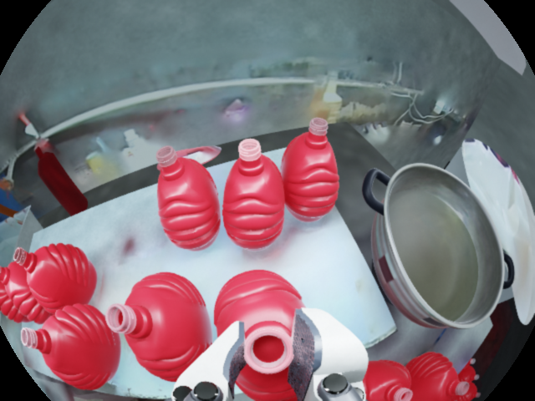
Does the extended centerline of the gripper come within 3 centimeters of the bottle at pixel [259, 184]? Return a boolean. False
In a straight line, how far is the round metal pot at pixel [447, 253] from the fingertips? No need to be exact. Roughly 40 centimeters.
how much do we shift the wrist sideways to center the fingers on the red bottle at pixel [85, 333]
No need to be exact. Left 22 centimeters.
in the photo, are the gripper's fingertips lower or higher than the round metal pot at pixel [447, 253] Lower.
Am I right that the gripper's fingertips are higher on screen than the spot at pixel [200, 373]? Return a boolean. True.
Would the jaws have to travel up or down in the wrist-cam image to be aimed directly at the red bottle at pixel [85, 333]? Down.
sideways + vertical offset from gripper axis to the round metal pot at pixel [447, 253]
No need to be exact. Right 35 centimeters, down 7 centimeters.
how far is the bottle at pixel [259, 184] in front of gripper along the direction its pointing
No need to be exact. Roughly 14 centimeters.
